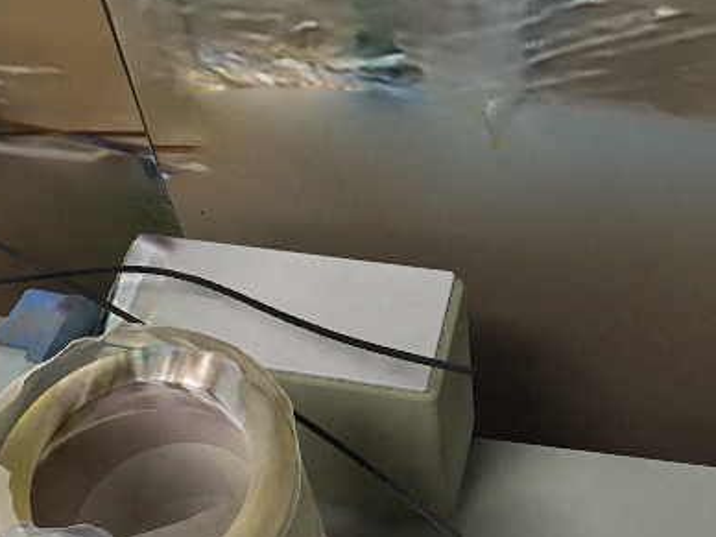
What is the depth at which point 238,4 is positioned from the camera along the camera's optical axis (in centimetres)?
52.4

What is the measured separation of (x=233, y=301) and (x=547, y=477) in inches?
7.82

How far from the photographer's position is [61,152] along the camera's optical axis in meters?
0.657

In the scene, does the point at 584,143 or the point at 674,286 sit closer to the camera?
the point at 584,143

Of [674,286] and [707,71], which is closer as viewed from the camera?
[707,71]

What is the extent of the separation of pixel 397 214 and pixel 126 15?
171 millimetres

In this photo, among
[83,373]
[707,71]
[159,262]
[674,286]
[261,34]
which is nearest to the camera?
[83,373]

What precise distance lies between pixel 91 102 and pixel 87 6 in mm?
67

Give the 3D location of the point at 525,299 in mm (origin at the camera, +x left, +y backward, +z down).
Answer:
(-92, -656, 17)

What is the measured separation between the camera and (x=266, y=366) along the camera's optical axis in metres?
0.528

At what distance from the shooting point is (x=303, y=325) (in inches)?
18.70

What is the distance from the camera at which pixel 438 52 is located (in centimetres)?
52.3

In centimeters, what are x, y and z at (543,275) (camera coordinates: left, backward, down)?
(-9.9, -63.5, 0.4)

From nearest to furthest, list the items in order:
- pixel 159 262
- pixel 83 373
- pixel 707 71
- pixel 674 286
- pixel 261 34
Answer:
pixel 83 373 < pixel 707 71 < pixel 261 34 < pixel 159 262 < pixel 674 286

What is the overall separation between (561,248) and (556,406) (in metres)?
0.159

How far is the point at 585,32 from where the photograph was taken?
498 millimetres

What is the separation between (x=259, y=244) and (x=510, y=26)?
0.218 m

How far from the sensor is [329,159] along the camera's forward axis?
0.594 metres

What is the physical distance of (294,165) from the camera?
603 mm

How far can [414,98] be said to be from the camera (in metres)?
0.549

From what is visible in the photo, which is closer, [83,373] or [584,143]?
[83,373]

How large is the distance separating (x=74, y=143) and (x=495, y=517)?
0.303m

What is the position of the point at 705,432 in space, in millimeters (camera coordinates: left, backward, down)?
(-213, -725, 100)
